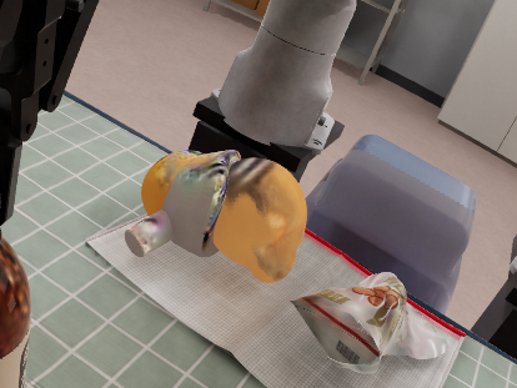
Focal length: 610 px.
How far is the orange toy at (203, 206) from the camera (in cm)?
56.6
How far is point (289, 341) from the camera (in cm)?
53.9
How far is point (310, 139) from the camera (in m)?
0.86
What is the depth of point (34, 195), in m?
0.59
